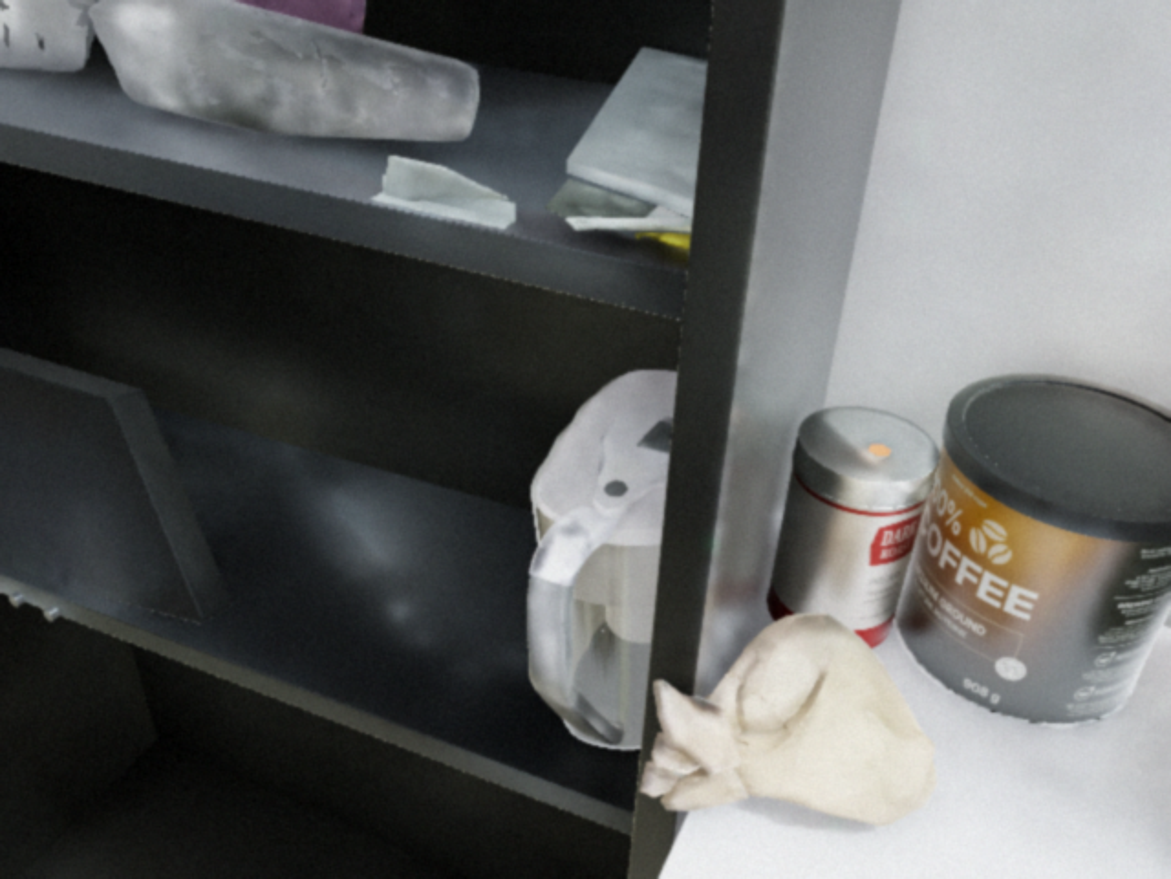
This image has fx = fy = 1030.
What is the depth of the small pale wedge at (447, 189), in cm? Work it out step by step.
Physical span ≈ 2.4 cm
Edges: (442, 215), (452, 170)
Span in the image = √((452 - 442)² + (215 - 170)²) = 46 px
Distance from the camera = focal length · physical span / span in the image = 1030 · 2.4 / 46 = 53.7 cm
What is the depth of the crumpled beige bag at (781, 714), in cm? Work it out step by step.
Physical span ≈ 15.4 cm
Edges: (657, 705), (918, 724)
Span in the image = √((918 - 657)² + (724 - 705)²) = 262 px
Distance from the camera = focal length · physical span / span in the image = 1030 · 15.4 / 262 = 60.5 cm
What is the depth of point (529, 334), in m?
0.900
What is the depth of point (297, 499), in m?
1.019
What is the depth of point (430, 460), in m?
1.029
